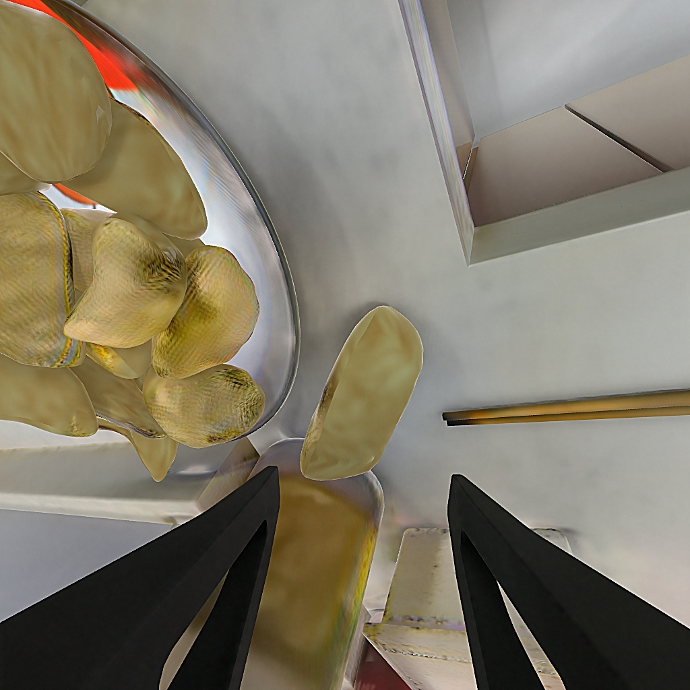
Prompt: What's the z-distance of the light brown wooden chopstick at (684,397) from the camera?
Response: The camera is 14.4cm from the light brown wooden chopstick at (684,397).

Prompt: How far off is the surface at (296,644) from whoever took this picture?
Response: The depth is 15.5cm.

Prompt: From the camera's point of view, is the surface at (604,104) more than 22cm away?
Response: yes

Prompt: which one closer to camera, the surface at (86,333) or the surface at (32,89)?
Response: The surface at (32,89) is nearer the lens.

